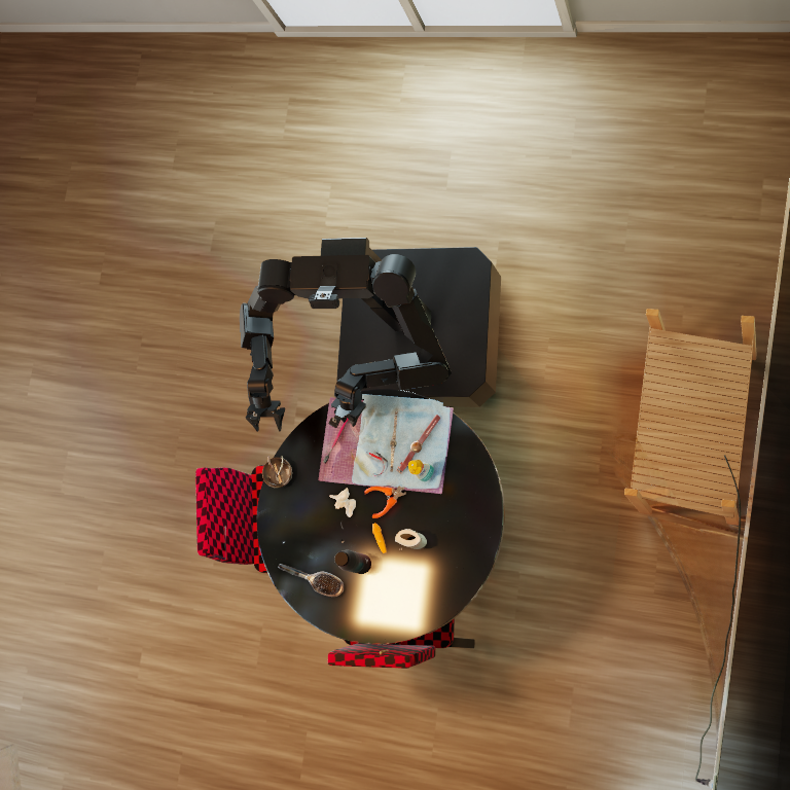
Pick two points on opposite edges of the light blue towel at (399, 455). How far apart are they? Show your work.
Actual span ~ 31.8 cm
Endpoints: (397, 487), (405, 397)
Apparent span = sqrt((405 - 397)**2 + (487 - 397)**2) = 90 px
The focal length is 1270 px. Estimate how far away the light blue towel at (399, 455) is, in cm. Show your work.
Depth = focal length * actual span / apparent span = 1270 * 31.8 / 90 = 448.7 cm
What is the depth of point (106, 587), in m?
5.443
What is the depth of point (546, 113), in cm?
534.2
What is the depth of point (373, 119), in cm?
555.1
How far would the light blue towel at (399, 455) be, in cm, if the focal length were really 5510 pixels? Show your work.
Depth = focal length * actual span / apparent span = 5510 * 31.8 / 90 = 1946.9 cm
